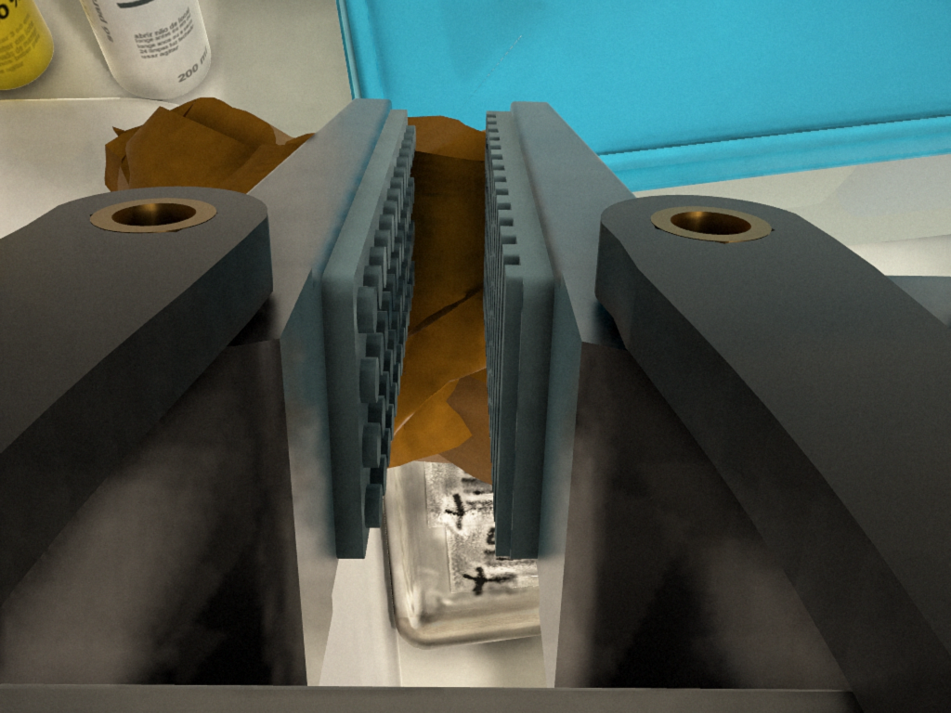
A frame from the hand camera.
Is the target, the metal instrument tray at (410, 548), left or right of where the fingers are?
Left
With 20 inches more along my pointing direction, would I still be short of the metal instrument tray at (410, 548)? True or false?
False
Per the end effector's camera, does it need to go up or down to point at the metal instrument tray at (410, 548)?
Down
